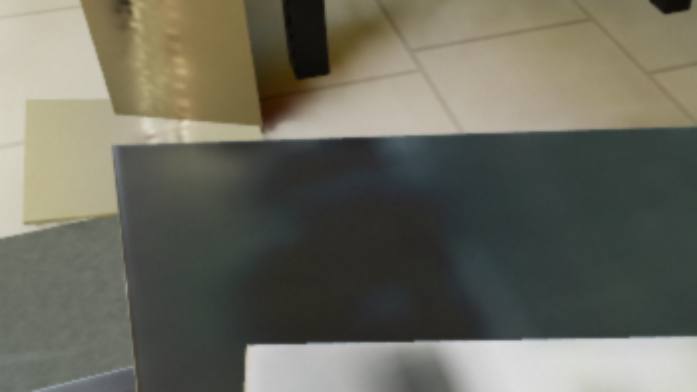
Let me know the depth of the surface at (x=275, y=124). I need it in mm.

1092

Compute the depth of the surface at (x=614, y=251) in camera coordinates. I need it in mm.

142

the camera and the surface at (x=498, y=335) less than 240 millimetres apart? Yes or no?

yes

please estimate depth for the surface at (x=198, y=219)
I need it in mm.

155

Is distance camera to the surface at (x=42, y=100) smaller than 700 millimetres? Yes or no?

no

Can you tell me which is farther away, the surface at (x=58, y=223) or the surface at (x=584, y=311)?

surface at (x=58, y=223)

